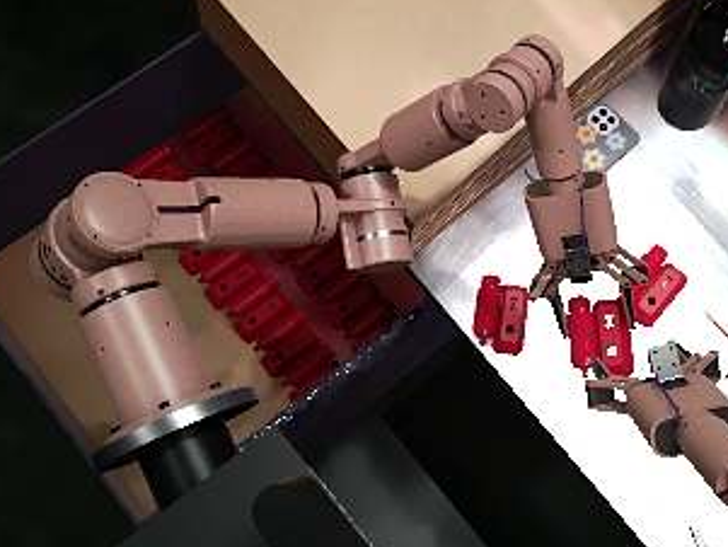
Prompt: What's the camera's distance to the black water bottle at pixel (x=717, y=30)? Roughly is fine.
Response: 1.4 meters

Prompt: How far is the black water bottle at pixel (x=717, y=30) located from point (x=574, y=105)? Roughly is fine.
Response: 0.2 meters

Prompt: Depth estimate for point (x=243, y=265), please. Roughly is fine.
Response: 1.8 meters

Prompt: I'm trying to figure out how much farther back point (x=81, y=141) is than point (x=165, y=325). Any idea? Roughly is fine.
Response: 0.6 meters

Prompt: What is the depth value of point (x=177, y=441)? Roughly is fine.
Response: 1.1 meters

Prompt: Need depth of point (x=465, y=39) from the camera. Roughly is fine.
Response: 1.4 meters

